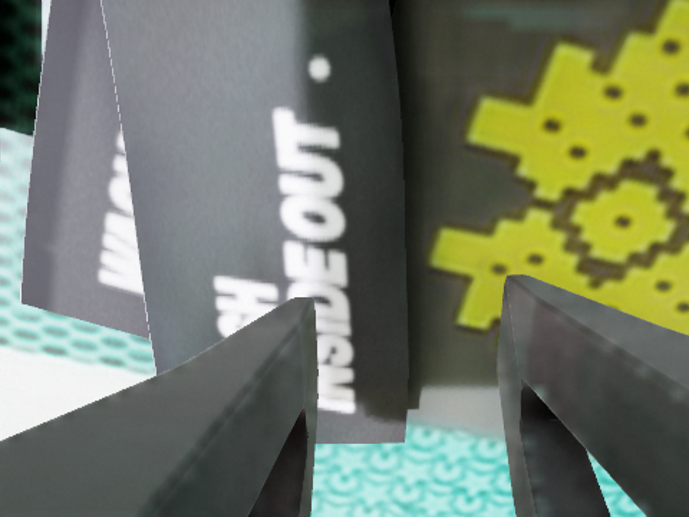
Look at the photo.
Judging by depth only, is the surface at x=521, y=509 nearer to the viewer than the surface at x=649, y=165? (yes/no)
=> Yes
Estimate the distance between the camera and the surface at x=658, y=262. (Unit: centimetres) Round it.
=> 12 cm
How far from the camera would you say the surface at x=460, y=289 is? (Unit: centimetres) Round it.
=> 12 cm
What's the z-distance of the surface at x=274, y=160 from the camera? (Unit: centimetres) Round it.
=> 10 cm
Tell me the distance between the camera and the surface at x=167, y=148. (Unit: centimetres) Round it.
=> 10 cm
